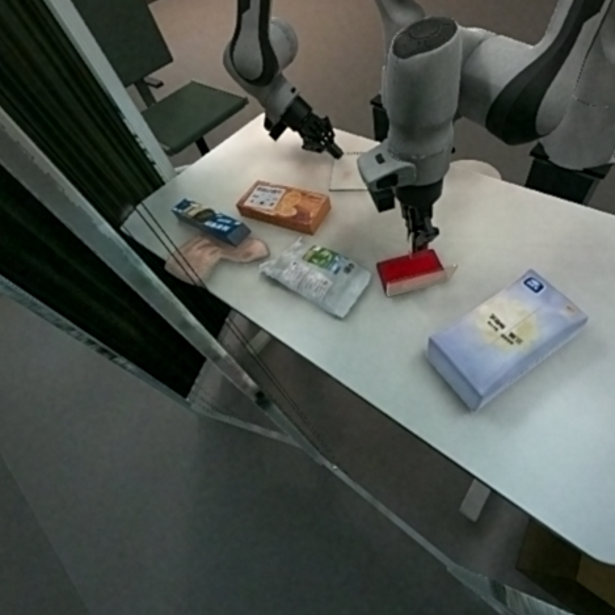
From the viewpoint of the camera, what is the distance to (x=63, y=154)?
0.822 meters

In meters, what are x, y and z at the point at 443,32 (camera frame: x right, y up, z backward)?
(0.146, 0.292, -0.350)

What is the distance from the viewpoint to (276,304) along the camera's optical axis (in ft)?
2.442

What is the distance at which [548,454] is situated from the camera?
49.7 cm

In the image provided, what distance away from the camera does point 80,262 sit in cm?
90.8

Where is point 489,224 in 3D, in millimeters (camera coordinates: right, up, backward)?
(395, 180, -727)

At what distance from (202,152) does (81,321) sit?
1.372 m

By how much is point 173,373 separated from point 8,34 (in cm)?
92.0

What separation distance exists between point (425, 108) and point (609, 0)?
20.1 centimetres

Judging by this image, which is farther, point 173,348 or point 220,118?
point 220,118

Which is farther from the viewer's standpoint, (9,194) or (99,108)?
(99,108)

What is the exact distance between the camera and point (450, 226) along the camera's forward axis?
29.48 inches

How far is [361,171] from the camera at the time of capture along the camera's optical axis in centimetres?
49.8

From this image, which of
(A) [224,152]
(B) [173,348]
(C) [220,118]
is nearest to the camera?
(A) [224,152]

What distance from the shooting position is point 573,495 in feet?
1.534

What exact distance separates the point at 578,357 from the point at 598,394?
6.1 cm

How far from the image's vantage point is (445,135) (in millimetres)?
433
